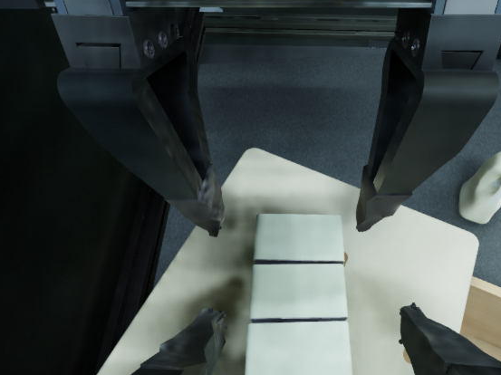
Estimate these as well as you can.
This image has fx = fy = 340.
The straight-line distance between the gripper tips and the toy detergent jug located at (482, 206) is 220 mm.
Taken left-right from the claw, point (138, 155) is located 55 mm to the left.
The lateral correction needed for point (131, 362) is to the left.
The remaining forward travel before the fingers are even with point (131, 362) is 8 mm.
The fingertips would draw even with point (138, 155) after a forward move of 16 mm.
